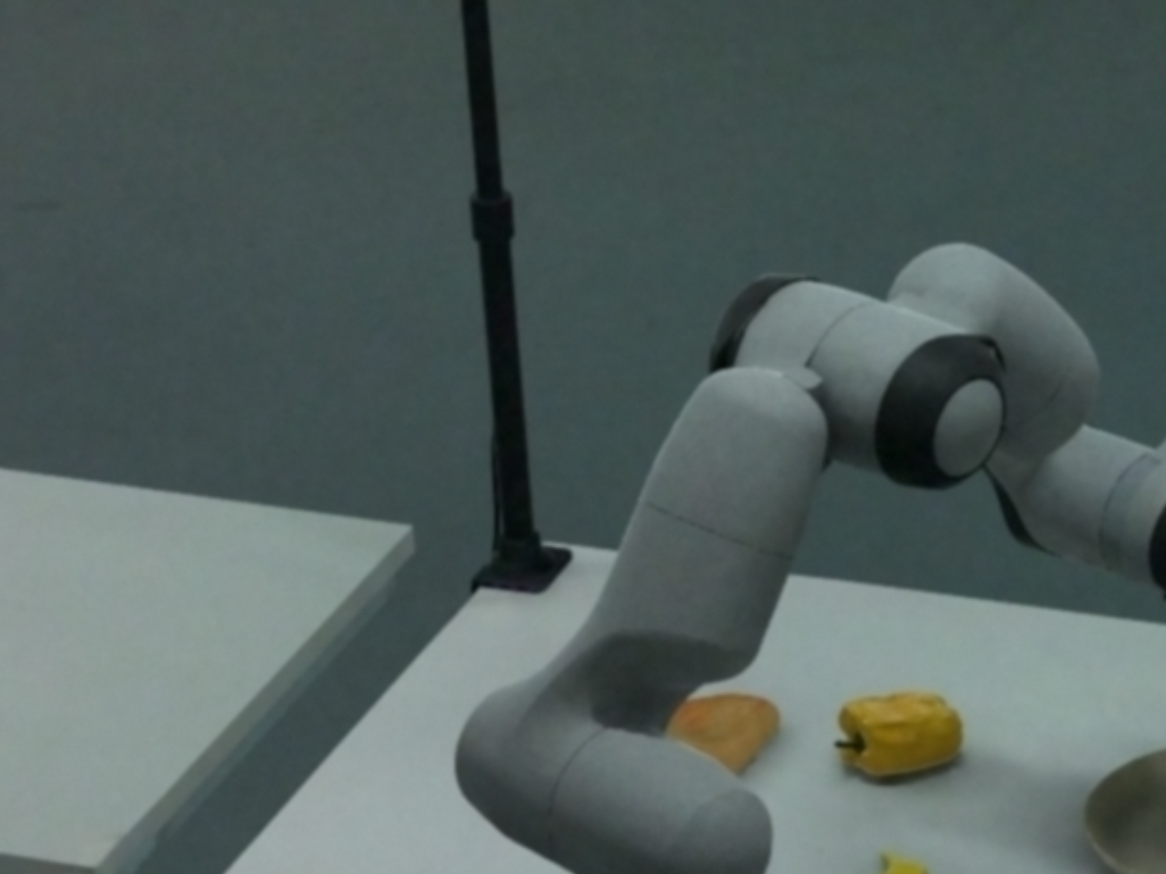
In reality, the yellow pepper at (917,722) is 0.06 m wide.
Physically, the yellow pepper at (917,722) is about 0.10 m in length.
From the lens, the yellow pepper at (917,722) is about 4.44 m away.
